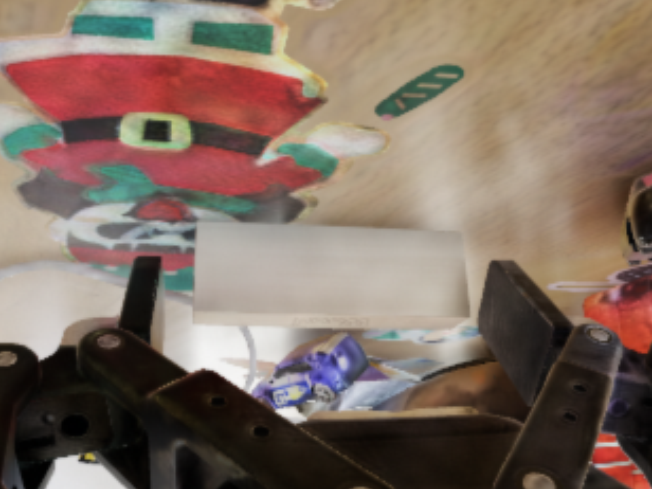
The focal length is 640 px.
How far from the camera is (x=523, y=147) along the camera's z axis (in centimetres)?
13.9

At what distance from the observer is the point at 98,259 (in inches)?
7.69

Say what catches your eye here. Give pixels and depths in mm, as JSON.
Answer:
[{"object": "white charger cable", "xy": [24, 267], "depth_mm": 191}, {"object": "small wooden block", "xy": [352, 280], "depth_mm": 171}]

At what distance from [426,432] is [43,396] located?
0.215 feet

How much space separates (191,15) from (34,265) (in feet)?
0.419

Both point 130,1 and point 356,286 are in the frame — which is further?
point 356,286

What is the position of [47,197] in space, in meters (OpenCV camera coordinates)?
(-0.071, -0.013, 0.152)

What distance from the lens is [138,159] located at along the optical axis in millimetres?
137

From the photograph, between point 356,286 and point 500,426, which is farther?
point 356,286

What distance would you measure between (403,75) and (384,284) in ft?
0.235

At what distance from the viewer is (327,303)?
0.548ft

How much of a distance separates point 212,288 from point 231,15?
0.274 ft

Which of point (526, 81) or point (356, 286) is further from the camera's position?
point (356, 286)

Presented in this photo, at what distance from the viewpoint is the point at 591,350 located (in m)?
0.121

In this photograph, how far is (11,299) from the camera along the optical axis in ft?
0.770

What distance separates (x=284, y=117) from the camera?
0.125m

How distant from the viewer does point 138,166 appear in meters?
0.140

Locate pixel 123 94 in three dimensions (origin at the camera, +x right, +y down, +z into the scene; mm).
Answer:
(-38, -29, 114)
